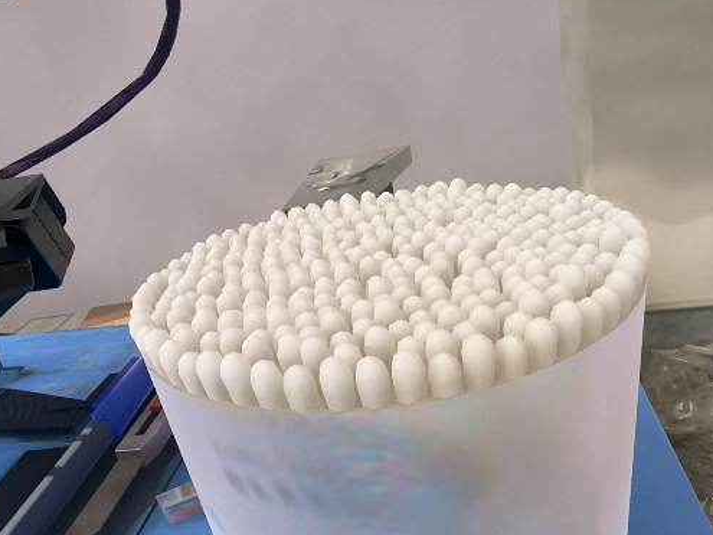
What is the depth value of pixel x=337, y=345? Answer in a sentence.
It's roughly 9.6 centimetres from the lens.
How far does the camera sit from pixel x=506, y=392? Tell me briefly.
Maybe 9.1 centimetres.
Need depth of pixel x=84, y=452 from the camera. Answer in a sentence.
It's 20.3 centimetres away.
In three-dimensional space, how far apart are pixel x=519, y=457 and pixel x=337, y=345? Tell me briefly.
3.1 centimetres
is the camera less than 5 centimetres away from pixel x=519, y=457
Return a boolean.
false
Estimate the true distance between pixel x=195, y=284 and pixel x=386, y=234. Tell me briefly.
Roughly 4.1 centimetres.
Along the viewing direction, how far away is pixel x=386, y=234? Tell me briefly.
Looks like 14.0 centimetres.
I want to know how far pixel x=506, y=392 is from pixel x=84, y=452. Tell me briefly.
Roughly 16.0 centimetres in a straight line.
